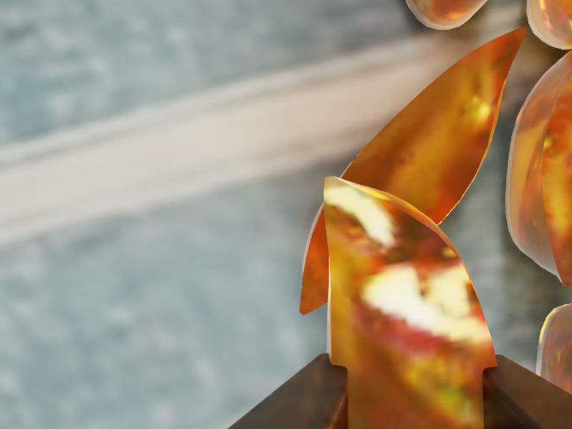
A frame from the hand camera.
| point (351, 105) depth from viewpoint (meters) | 0.170 |
| point (199, 262) depth from viewpoint (meters) | 0.170 |
| point (272, 277) depth from viewpoint (meters) | 0.168 |
| point (61, 270) depth from viewpoint (meters) | 0.173 |
| point (30, 133) depth from viewpoint (meters) | 0.177 |
| point (388, 93) depth from viewpoint (meters) | 0.169 |
